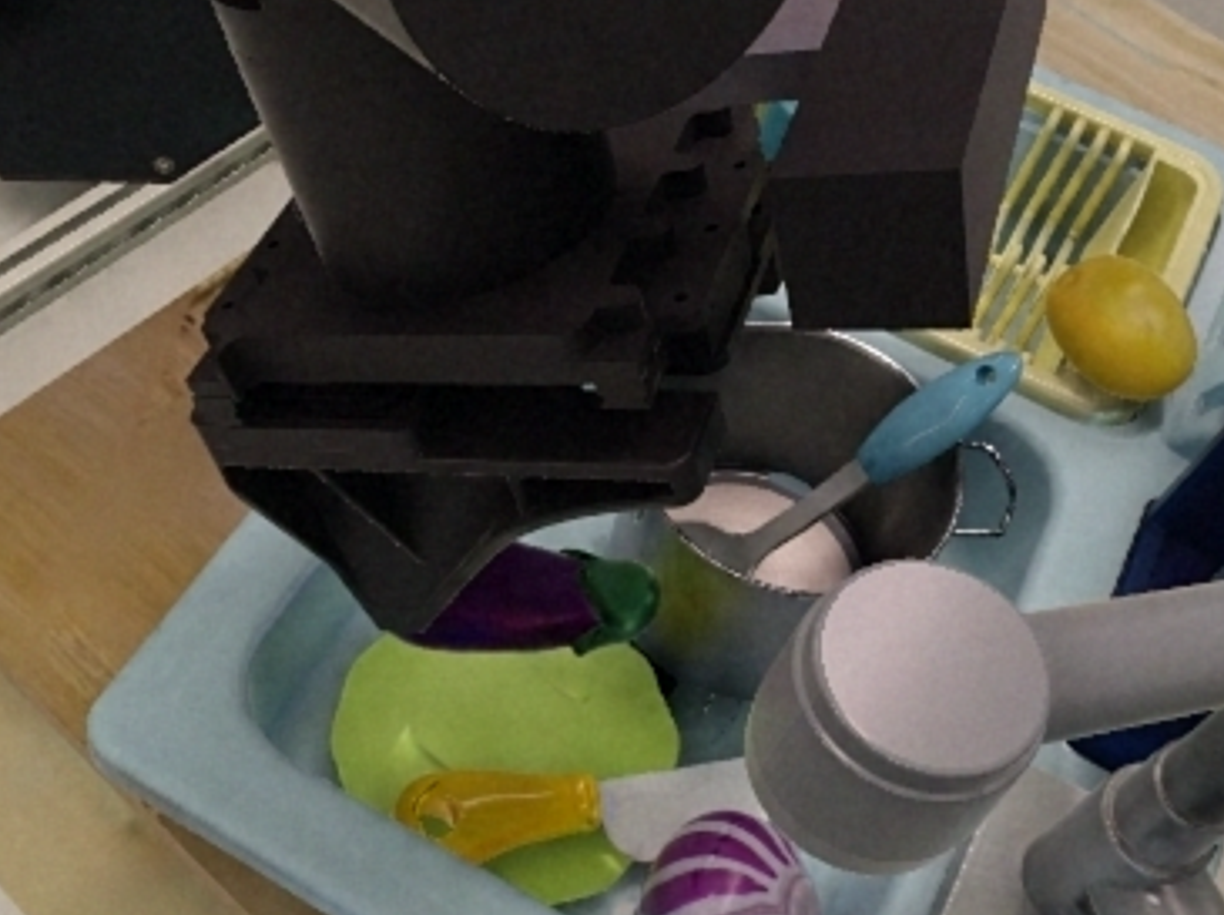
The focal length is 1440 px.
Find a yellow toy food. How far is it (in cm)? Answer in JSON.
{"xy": [1104, 316], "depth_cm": 42.3}
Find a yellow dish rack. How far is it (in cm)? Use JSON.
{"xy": [1151, 216], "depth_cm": 50.6}
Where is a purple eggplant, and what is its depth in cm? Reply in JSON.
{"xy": [561, 604], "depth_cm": 34.9}
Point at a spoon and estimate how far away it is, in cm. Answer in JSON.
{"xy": [920, 413], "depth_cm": 41.1}
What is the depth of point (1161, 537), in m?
0.417
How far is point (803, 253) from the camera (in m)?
0.197
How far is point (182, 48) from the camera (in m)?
0.588
